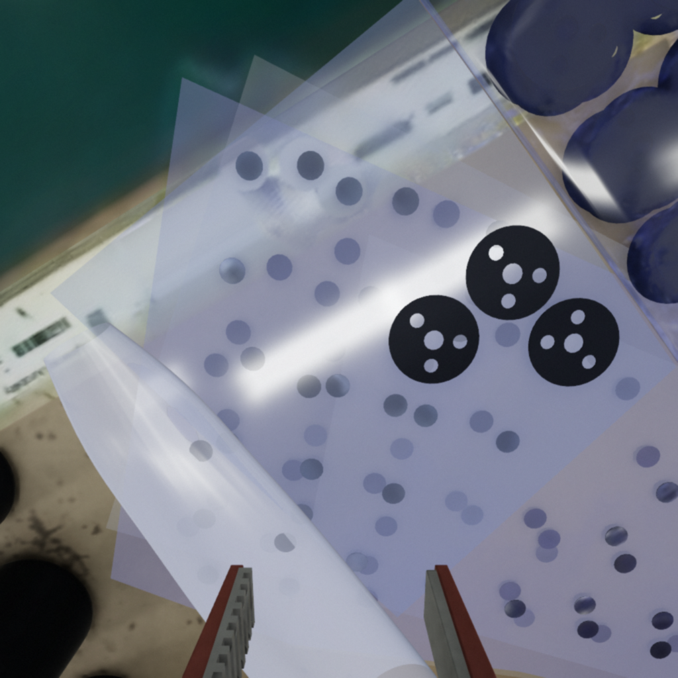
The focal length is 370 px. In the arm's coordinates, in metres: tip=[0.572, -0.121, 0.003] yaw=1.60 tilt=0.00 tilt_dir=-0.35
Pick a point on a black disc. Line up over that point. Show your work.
Black disc: at (524, 254)
Where the gripper would land: (339, 451)
Gap right in the image ~ 0.091 m
Gap up in the image ~ 0.105 m
Image right, in the arm's axes = (cos(yaw), sin(yaw)) = (cos(1.60), sin(1.60)) = (-0.029, 1.000)
Image up, in the arm's axes = (-sin(yaw), cos(yaw)) = (-1.000, -0.029)
Move = gap right * image right + gap up * image up = 0.091 * (-0.029, 1.000) + 0.105 * (-1.000, -0.029) = (-0.108, 0.088) m
Goal = tip + move = (0.572, -0.121) + (-0.108, 0.088) = (0.464, -0.033) m
Distance to move = sqrt((-0.108)**2 + 0.088**2) = 0.139 m
Lined up before moving (within 0.02 m)? 0.139 >= 0.02, so no
